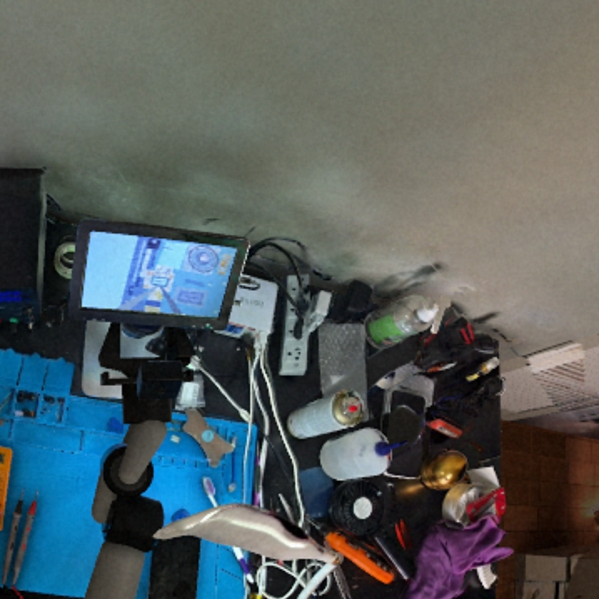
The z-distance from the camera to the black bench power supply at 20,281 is 0.604 meters.
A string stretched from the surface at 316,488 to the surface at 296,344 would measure 0.243 meters.
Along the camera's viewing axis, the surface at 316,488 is 0.831 meters out.
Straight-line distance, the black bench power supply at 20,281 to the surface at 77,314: 0.151 meters.
